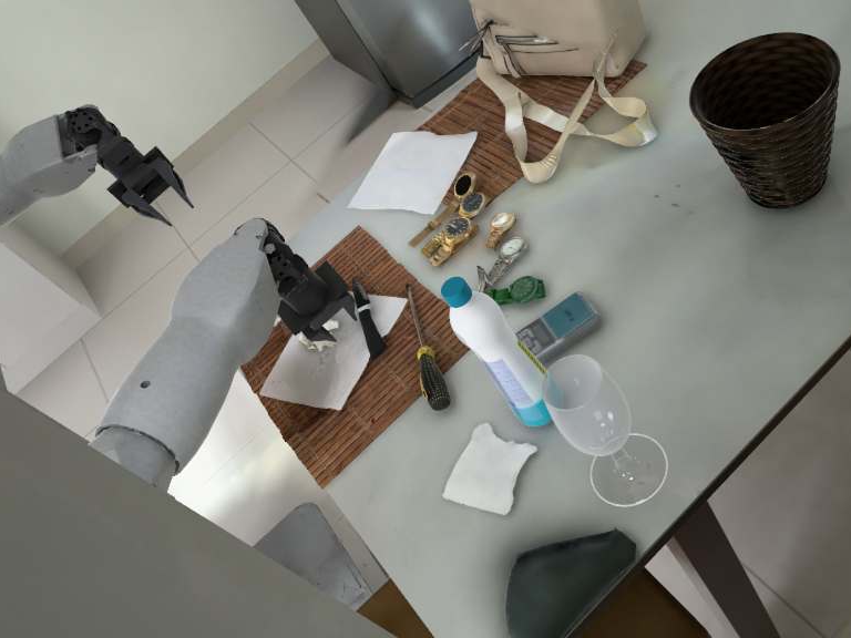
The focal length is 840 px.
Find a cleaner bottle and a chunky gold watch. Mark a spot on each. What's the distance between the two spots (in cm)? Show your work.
Cleaner bottle: pixel (522, 383), depth ≈ 101.3 cm
Chunky gold watch: pixel (457, 240), depth ≈ 132.6 cm
Offset across the image ≈ 22.4 cm
Depth offset = 132.6 − 101.3 = 31.3 cm
Straight-line distance = √(offset across the image² + depth offset²) = √(22.4² + 31.3²) = 38.5 cm
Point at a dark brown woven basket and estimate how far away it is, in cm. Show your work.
Location: (791, 81)
Edges: (753, 202), (769, 34)
Span in pixels = √((769 − 753)² + (202 − 34)²) = 169 px
Actual span ≈ 21.5 cm
Depth = focal length × actual span ÷ span in pixels = 840 × 21.5 ÷ 169 = 106.9 cm
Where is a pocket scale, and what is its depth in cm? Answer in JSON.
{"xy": [543, 336], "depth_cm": 114.8}
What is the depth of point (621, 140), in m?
1.324
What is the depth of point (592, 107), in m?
1.427
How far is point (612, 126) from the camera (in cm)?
138.1
